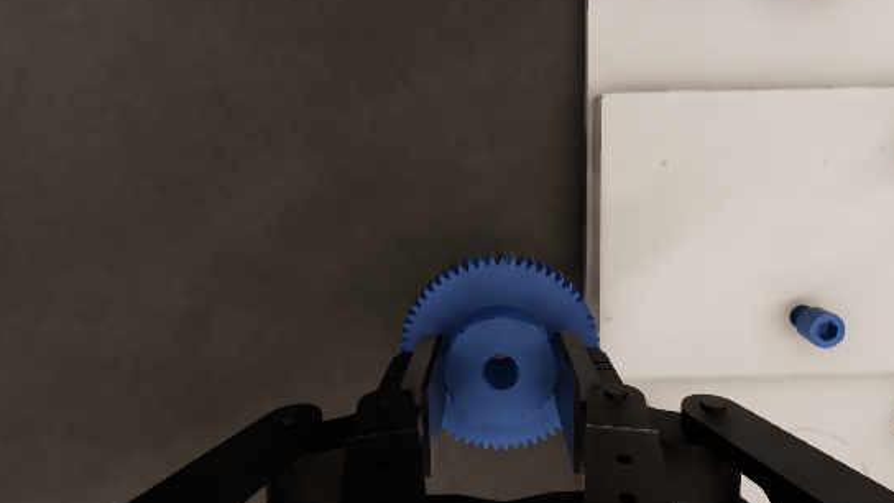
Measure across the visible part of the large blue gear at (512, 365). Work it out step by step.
True size ≈ 6.1 cm
Edges: (459, 264), (548, 432)
Apparent size = √((548 - 459)² + (432 - 264)²) = 190 px
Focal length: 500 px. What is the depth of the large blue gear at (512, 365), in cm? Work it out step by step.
Depth = focal length · true size / apparent size = 500 · 6.1 / 190 = 16.1 cm
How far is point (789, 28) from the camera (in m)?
0.187
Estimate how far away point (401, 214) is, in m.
0.201
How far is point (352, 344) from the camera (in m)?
0.208
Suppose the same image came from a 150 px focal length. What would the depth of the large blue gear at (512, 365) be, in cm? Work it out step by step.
Depth = focal length · true size / apparent size = 150 · 6.1 / 190 = 4.8 cm
